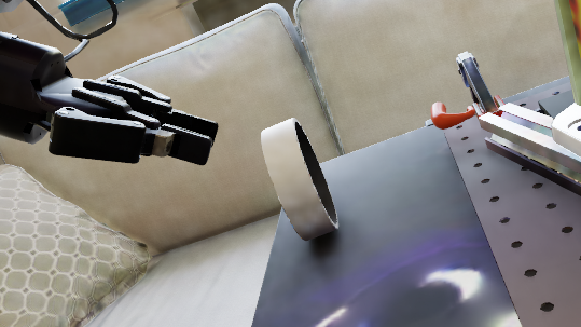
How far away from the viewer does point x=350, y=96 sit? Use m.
1.27
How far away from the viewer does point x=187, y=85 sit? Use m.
1.39
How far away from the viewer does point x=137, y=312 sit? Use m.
1.17
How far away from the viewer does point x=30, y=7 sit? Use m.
1.78
